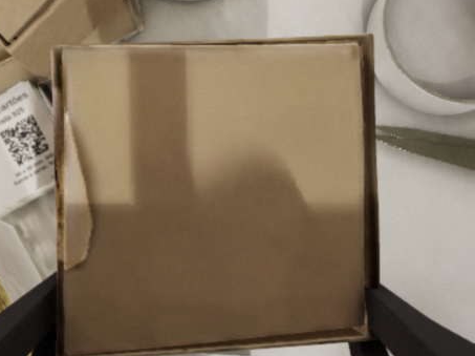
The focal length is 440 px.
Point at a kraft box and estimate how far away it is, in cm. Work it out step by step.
Pixel: (158, 147)
Opposite edges: (55, 204), (377, 191)
Size in the image = √((377 - 55)² + (204 - 191)²) = 322 px
Actual size ≈ 8.1 cm
Depth = focal length × actual size / size in the image = 440 × 8.1 / 322 = 11.1 cm
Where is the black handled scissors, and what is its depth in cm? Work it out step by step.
Pixel: (424, 140)
Opposite edges: (423, 156), (428, 131)
Size in the image = √((428 - 423)² + (156 - 131)²) = 25 px
Actual size ≈ 1.4 cm
Depth = focal length × actual size / size in the image = 440 × 1.4 / 25 = 24.6 cm
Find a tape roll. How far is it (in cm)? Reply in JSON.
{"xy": [389, 61], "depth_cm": 21.3}
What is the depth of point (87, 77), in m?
0.111
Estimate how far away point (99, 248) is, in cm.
10.8
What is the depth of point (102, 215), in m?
0.108
